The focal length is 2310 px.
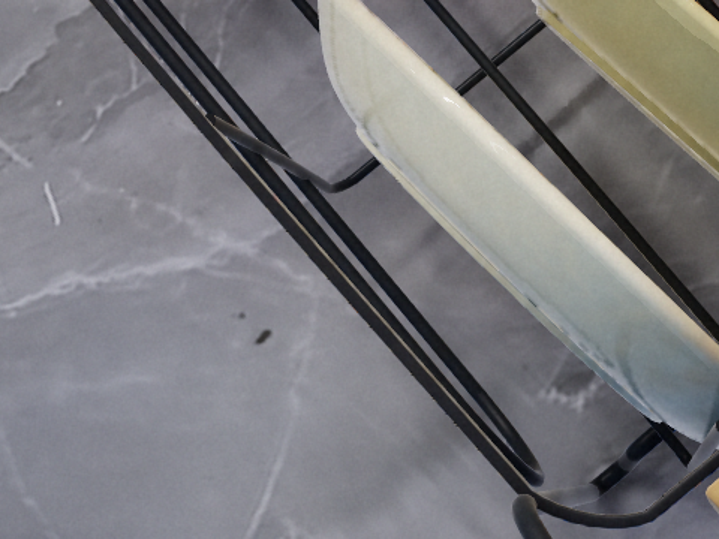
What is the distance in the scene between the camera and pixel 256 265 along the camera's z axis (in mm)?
608

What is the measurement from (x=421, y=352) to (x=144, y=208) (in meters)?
0.147

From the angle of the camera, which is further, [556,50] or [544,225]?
[556,50]

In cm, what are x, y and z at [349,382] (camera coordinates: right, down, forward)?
(-0.3, 2.9, 60.1)

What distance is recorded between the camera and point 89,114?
2.032 ft

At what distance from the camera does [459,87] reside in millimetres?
584

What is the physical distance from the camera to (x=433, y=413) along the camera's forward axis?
1.959ft

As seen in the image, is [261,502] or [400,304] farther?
[261,502]

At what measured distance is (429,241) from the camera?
603 millimetres

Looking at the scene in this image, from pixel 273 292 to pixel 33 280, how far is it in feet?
0.213

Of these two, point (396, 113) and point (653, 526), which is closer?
point (396, 113)

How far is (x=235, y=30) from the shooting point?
61.7 cm

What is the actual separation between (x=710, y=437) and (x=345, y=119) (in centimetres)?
18.3

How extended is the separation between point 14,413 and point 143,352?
0.125ft

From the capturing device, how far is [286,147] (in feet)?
2.004

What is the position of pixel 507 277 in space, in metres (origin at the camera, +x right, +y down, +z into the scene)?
(0.030, 0.002, 0.468)

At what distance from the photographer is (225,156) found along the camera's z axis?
1.485 feet
